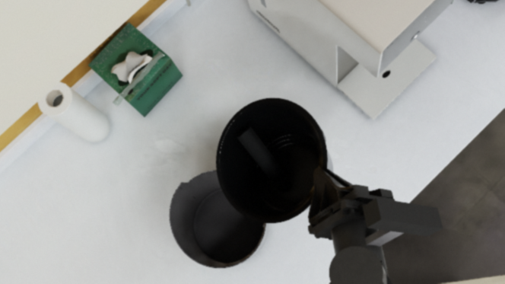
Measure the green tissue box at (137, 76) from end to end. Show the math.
Physical size ≈ 15.7 cm
Edges: (105, 47), (161, 98)
Size in the image = √((161 - 105)² + (98 - 47)²) = 76 px
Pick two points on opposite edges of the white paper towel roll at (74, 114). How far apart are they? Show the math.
Physical size ≈ 6.2 cm
Edges: (65, 127), (86, 100)
Size in the image = √((86 - 65)² + (127 - 100)²) = 34 px
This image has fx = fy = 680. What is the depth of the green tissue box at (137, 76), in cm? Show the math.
Depth = focal length · physical size / size in the image = 680 · 15.7 / 76 = 140.5 cm
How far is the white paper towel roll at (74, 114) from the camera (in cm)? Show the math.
Depth = focal length · physical size / size in the image = 680 · 6.2 / 34 = 124.0 cm
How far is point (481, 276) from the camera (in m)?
1.95
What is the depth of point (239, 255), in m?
1.25
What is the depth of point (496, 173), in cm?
202.9
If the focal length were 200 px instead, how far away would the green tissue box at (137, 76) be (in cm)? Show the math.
Depth = focal length · physical size / size in the image = 200 · 15.7 / 76 = 41.3 cm
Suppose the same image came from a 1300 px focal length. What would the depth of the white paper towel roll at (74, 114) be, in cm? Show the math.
Depth = focal length · physical size / size in the image = 1300 · 6.2 / 34 = 237.1 cm
